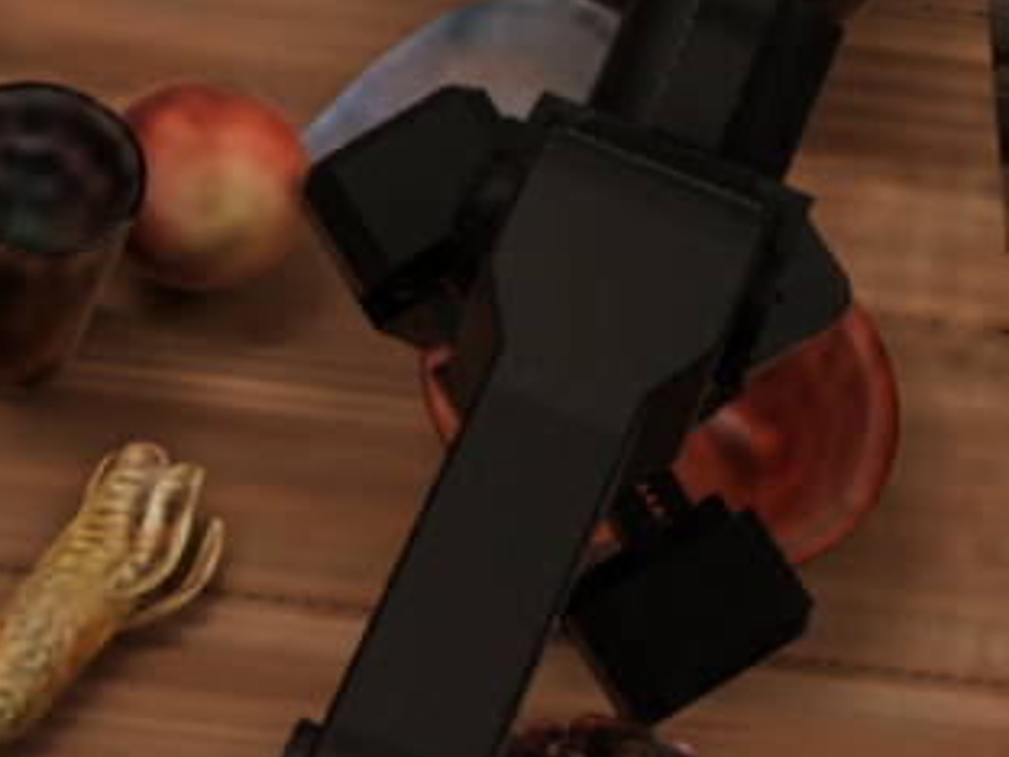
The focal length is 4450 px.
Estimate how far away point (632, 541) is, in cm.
126.1
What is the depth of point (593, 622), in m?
1.255
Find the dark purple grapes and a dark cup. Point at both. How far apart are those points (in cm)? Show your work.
Dark purple grapes: pixel (609, 745), depth ≈ 150.1 cm
Dark cup: pixel (24, 147), depth ≈ 156.0 cm
Offset across the image ≈ 28.2 cm
Depth offset = 156.0 - 150.1 = 5.9 cm
Straight-line distance = √(offset across the image² + depth offset²) = √(28.2² + 5.9²) = 28.8 cm
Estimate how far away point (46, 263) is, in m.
1.499
